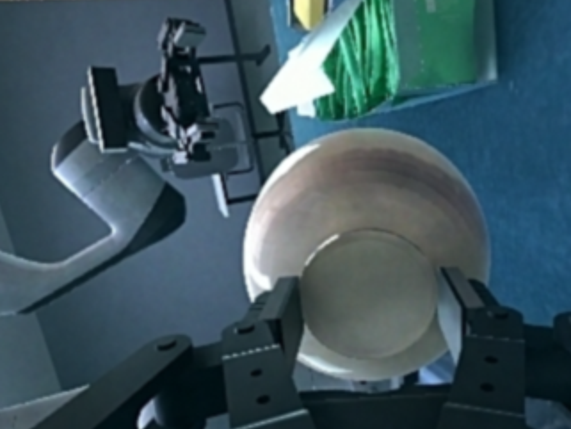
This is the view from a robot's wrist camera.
straight-line distance the white bowl located at 383,210 to the spot at pixel 527,123 = 25.5 cm
more distant of the white bowl located at 383,210 / the spot at pixel 500,380 = the white bowl located at 383,210
the spot at pixel 518,164 to the spot at pixel 402,121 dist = 20.7 cm
est. distance the spot at pixel 385,212 to the spot at pixel 500,380 = 8.4 cm
